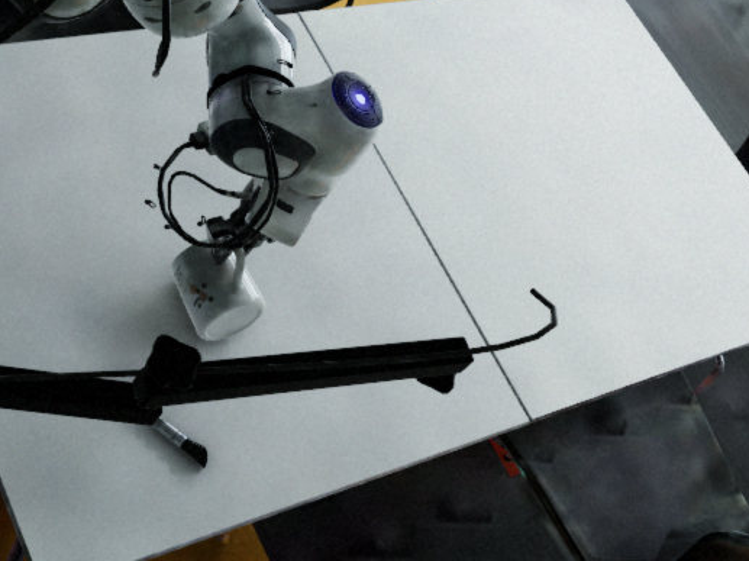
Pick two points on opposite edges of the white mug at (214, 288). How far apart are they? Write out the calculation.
True size ≈ 9.2 cm
Edge pixels: (184, 301), (250, 275)
Apparent size = √((250 − 184)² + (301 − 275)²) = 71 px
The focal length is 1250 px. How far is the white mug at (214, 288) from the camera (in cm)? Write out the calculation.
Distance = focal length × true size ÷ apparent size = 1250 × 9.2 ÷ 71 = 162.0 cm
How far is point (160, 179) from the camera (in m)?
1.392
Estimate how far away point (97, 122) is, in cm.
176.8
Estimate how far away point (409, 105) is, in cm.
202.4
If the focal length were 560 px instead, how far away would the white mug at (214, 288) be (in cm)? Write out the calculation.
Distance = focal length × true size ÷ apparent size = 560 × 9.2 ÷ 71 = 72.6 cm
